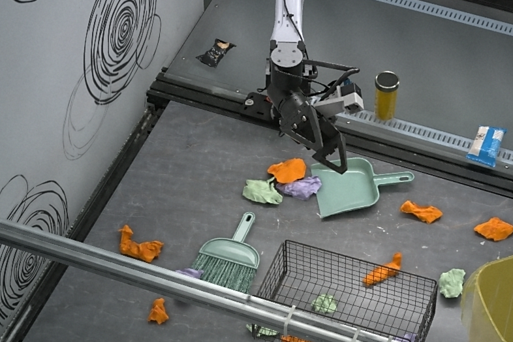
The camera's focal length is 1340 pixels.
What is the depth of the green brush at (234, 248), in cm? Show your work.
Actual size ≈ 10.7 cm
Opposite edges: (209, 240), (259, 257)
Apparent size = sqrt((259 - 209)^2 + (257 - 240)^2) = 53 px
Depth = focal length * actual size / apparent size = 1340 * 10.7 / 53 = 270.5 cm
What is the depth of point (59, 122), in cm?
253.2
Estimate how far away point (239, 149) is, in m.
2.824
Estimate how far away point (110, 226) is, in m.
2.678
